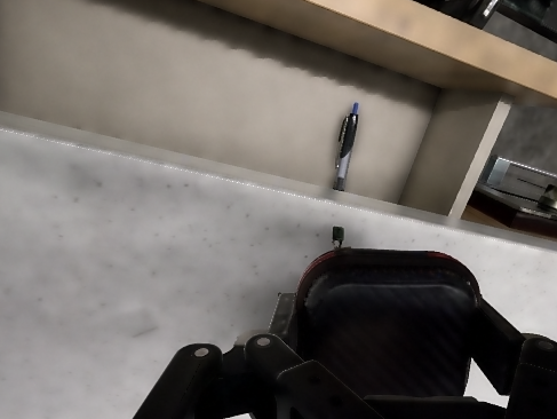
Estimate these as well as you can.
pixel column 404, row 198 vs pixel column 459, row 109 depth delta - 2.2 in
straight-line distance pixel column 404, row 198 to pixel column 455, row 364 - 9.7 in
lens-to-pixel column 313, row 346 distance - 5.1 in
